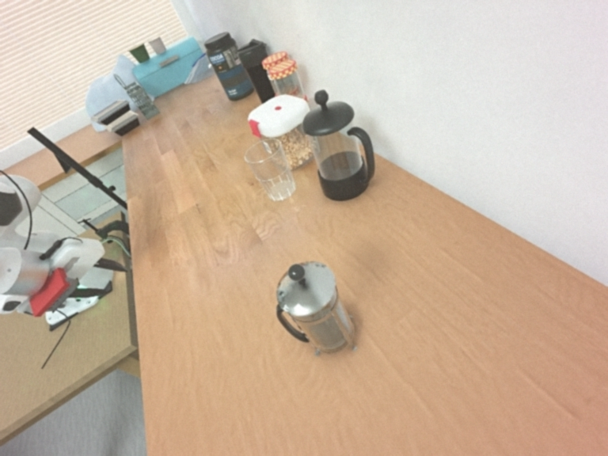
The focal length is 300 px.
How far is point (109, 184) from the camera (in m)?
1.510
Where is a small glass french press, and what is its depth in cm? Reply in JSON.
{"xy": [325, 327], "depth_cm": 36.5}
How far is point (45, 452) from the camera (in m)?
1.305
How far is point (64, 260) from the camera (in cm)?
59.8
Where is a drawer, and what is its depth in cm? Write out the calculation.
Position in the image: (84, 203)
Edges: (77, 190), (89, 212)
Size in pixels = sqrt((89 - 77)^2 + (212 - 190)^2) = 25 px
Physical size: about 12.7 cm
Depth = focal length * physical size / size in pixels = 300 * 12.7 / 25 = 152.4 cm
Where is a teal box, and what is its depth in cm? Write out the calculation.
Position in the image: (164, 79)
Edges: (140, 83), (201, 49)
Size in pixels = sqrt((201 - 140)^2 + (83 - 49)^2) = 70 px
Physical size: about 39.1 cm
Depth = focal length * physical size / size in pixels = 300 * 39.1 / 70 = 167.6 cm
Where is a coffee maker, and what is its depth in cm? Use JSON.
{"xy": [343, 176], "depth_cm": 61.0}
